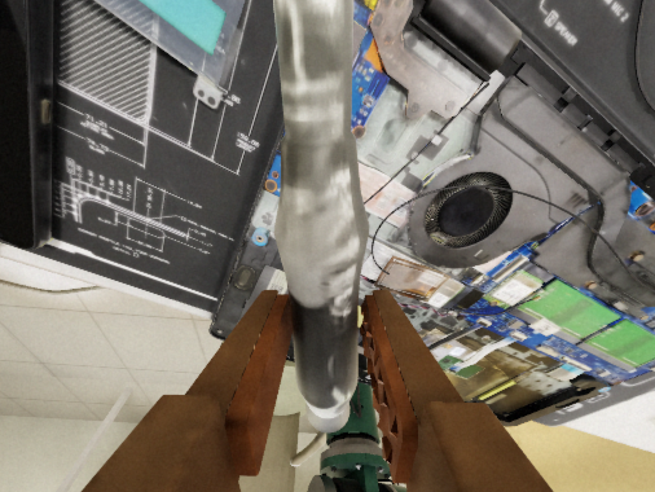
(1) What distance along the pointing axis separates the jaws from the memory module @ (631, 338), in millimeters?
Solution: 104 mm
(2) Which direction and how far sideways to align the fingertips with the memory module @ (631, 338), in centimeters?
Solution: right: 23.0 cm
